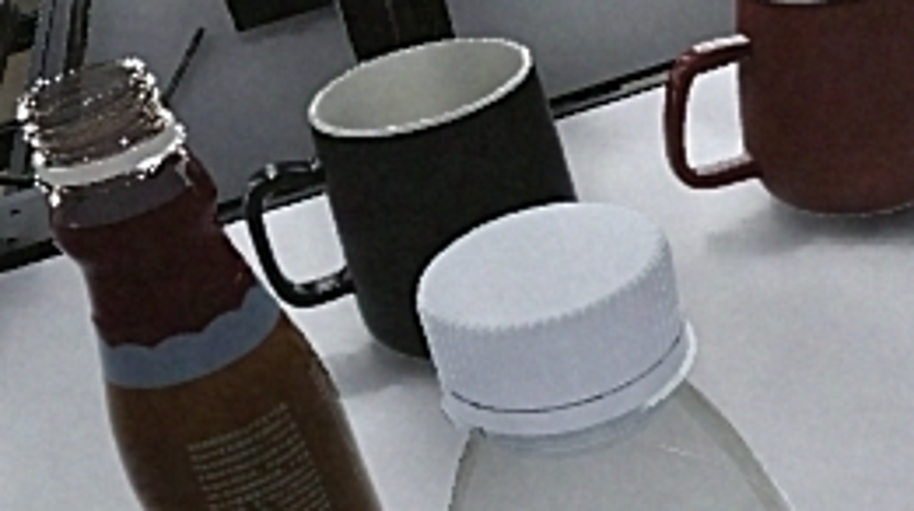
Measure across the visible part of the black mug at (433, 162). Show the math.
Real size: about 12.5 cm
Edge pixels: (301, 307), (530, 56)
Apparent size = sqrt((530 - 301)^2 + (307 - 56)^2) = 340 px
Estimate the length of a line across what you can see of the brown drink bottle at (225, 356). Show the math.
Real size: about 5.1 cm
Edge pixels: (108, 415), (295, 322)
Apparent size = sqrt((295 - 108)^2 + (415 - 322)^2) = 209 px
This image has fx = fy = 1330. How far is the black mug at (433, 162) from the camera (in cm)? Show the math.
Depth = focal length * real size / apparent size = 1330 * 12.5 / 340 = 48.9 cm
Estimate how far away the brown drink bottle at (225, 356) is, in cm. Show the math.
Depth = focal length * real size / apparent size = 1330 * 5.1 / 209 = 32.5 cm
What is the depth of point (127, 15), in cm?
125.1
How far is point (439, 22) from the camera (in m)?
0.754
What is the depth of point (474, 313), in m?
0.151
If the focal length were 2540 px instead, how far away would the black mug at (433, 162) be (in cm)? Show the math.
Depth = focal length * real size / apparent size = 2540 * 12.5 / 340 = 93.4 cm
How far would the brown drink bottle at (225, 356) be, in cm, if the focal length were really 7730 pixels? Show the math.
Depth = focal length * real size / apparent size = 7730 * 5.1 / 209 = 188.6 cm
